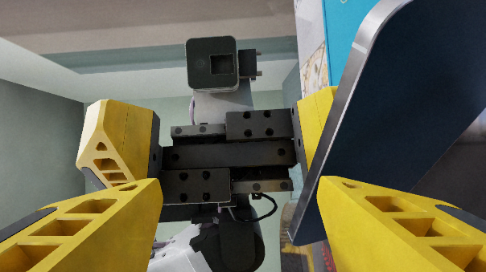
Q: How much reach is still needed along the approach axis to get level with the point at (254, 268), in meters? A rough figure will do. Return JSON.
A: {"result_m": 0.06}
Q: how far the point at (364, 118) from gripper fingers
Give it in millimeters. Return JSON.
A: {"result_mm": 57}
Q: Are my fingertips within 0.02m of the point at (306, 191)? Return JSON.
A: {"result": false}
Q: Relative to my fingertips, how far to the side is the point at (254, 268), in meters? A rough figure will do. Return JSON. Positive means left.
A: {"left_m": -0.02}
